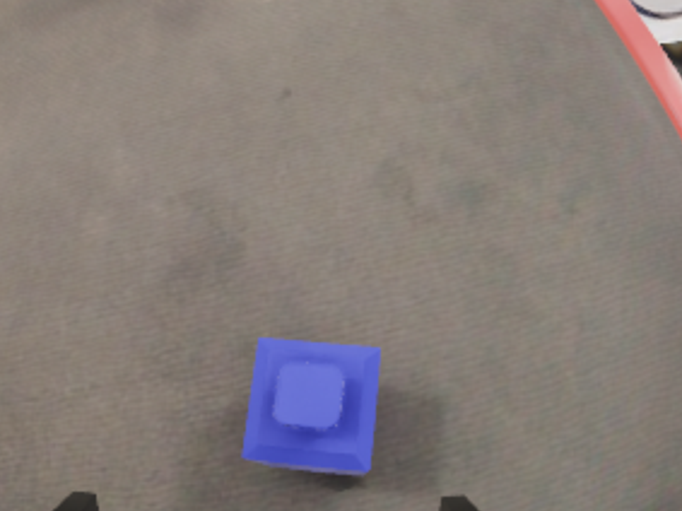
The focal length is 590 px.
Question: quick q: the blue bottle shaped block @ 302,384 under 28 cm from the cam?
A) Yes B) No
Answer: A)

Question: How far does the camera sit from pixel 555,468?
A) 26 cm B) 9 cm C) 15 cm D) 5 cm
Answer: A)

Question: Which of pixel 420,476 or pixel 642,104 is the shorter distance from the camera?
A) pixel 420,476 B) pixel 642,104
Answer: A)

